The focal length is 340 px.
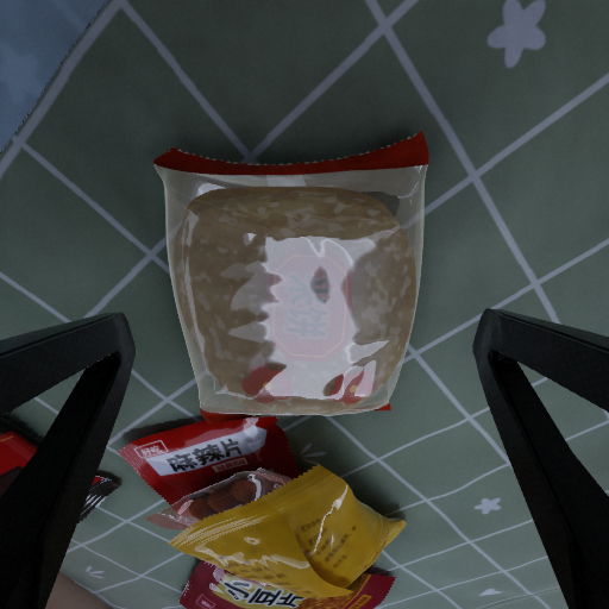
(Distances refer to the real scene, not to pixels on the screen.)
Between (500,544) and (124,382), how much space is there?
0.24m

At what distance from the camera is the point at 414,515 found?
0.20m

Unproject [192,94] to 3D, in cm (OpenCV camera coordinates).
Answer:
(-3.2, -6.0, 9.8)

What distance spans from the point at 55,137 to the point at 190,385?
101 millimetres

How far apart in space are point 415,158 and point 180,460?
0.16m

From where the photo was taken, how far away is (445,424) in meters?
0.16

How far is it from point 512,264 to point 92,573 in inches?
12.77

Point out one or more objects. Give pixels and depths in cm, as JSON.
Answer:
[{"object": "yellow snack packet", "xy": [274, 550], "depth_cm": 14.7}]

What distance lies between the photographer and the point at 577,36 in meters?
0.09

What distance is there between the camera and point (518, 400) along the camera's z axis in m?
0.08

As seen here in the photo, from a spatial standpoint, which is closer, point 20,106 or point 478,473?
point 20,106

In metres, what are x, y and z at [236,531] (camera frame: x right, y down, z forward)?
(-0.030, 0.099, 0.151)

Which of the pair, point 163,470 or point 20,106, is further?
point 163,470

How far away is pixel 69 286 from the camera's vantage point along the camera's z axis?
5.11 inches

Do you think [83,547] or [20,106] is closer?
[20,106]

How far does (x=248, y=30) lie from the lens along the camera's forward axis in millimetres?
91

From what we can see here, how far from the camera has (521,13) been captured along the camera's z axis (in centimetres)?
8.8

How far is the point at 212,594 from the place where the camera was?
22.8 cm
